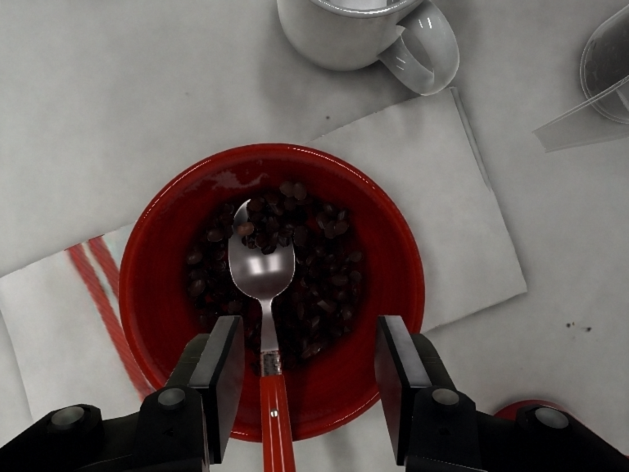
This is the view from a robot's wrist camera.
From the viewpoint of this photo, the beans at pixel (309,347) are 28.9 cm away.
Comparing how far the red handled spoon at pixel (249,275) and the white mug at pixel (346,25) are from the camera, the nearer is the white mug.
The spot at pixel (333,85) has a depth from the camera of 29.3 cm.
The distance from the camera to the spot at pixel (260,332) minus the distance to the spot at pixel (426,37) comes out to 7.4 cm.
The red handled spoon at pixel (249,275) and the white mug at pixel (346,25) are 15.6 cm apart.
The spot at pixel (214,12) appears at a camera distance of 28.6 cm.
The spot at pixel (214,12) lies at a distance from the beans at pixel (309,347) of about 21.7 cm.
